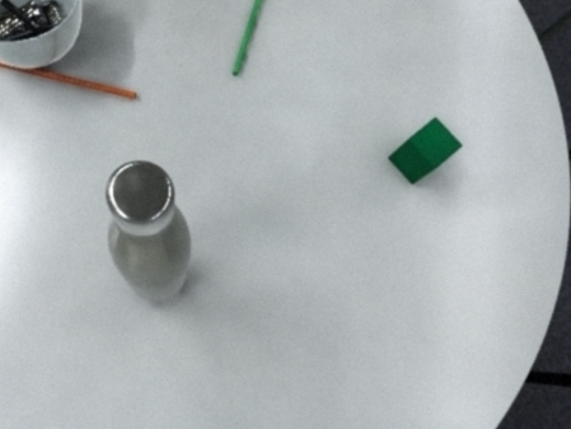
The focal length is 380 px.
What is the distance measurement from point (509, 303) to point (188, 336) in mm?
410

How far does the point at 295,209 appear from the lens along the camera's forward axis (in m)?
0.503

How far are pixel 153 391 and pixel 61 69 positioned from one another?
429mm

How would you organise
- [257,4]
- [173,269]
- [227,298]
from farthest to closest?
1. [257,4]
2. [227,298]
3. [173,269]

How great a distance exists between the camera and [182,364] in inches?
15.56

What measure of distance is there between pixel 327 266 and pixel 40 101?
16.69 inches

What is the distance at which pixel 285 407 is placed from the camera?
41.3 cm

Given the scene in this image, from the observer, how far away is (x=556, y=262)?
0.581 meters

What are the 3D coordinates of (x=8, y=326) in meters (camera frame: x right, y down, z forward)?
(-0.318, 0.125, 0.352)

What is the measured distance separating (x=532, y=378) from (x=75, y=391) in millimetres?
808

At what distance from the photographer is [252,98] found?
1.776ft

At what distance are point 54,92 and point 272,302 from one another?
0.389m

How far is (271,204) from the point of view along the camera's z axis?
0.496 metres

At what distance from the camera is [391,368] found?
466 mm

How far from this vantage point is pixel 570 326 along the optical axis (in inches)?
57.53

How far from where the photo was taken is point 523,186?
0.609m

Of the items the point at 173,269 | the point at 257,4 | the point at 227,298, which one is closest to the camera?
the point at 173,269

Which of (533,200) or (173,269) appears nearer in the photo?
(173,269)

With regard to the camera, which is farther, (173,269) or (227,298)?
(227,298)

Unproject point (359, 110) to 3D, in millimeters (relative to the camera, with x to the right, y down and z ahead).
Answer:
(82, -133, 581)

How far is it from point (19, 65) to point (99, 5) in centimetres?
15.6

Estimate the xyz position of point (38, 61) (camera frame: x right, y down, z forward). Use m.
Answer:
(-0.301, -0.180, 0.428)
